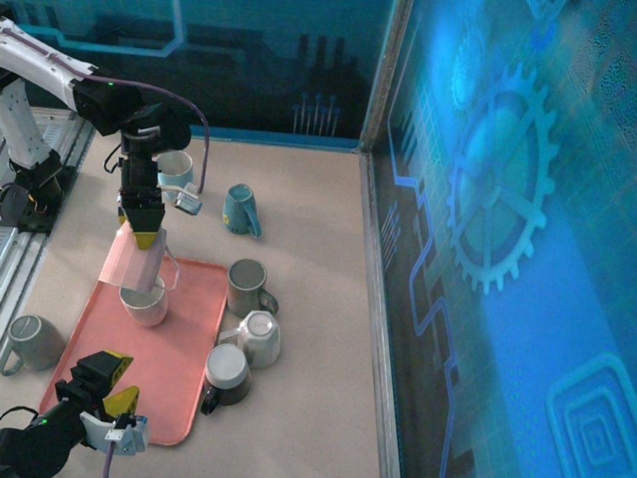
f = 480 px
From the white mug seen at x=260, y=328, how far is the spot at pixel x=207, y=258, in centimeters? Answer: 27.6 centimeters or so.
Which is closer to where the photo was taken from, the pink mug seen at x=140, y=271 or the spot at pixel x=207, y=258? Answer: The pink mug seen at x=140, y=271 is nearer.
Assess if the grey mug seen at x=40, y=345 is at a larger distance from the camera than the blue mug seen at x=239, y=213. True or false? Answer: false
